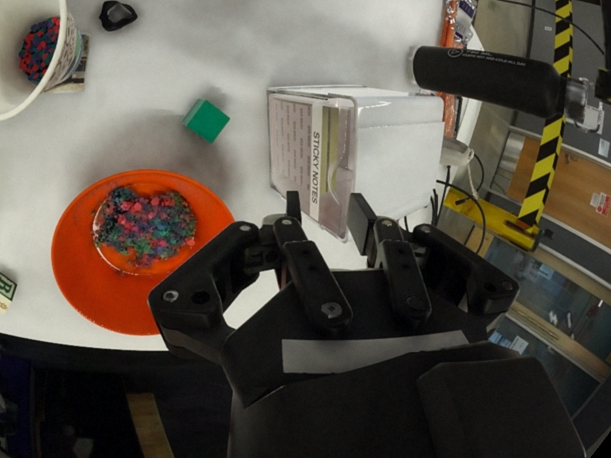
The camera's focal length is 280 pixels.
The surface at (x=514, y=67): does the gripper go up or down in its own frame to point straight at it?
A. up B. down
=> A.
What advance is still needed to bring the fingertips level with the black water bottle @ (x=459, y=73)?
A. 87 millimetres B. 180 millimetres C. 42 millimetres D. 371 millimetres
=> B.
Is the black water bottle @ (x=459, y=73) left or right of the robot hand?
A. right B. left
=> A.
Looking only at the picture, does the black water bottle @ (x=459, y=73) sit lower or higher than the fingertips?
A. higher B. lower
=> A.
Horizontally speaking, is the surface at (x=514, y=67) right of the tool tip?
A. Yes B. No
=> A.
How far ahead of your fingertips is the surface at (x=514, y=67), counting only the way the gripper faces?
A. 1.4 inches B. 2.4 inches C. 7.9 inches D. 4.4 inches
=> D.
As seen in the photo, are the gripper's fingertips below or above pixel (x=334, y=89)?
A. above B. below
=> B.
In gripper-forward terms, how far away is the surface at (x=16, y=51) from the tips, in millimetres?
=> 12 millimetres
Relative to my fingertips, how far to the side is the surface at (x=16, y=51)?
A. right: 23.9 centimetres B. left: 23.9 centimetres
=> B.
